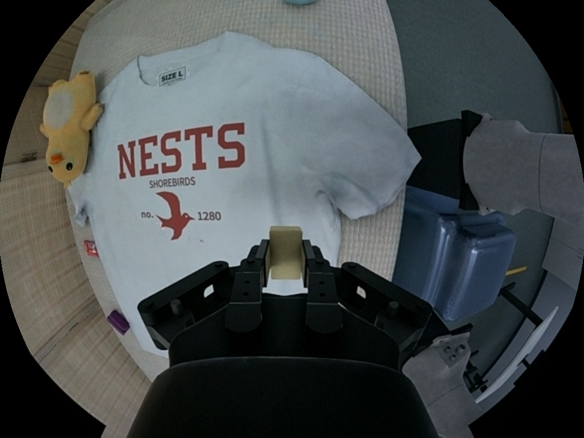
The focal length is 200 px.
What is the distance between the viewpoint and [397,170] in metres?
0.250

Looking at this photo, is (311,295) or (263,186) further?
(263,186)

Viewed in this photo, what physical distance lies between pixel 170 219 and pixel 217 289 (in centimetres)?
22.4

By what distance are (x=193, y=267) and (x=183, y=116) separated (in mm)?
234

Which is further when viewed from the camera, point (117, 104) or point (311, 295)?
point (117, 104)

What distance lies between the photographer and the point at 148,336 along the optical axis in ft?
1.185

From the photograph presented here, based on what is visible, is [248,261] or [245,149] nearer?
[248,261]

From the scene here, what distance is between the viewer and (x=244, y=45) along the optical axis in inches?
8.03

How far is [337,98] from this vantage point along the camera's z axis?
228 millimetres

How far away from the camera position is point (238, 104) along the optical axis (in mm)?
230

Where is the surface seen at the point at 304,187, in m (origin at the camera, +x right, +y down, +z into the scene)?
(0.016, -0.041, 0.261)

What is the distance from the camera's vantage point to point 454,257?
1.023 feet

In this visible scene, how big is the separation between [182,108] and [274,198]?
0.188 m

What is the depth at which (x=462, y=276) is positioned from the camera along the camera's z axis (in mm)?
288

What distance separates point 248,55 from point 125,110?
0.730ft

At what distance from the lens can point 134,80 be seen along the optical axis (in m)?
0.207

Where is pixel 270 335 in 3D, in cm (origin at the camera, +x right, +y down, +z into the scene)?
(-0.7, 4.1, 6.2)
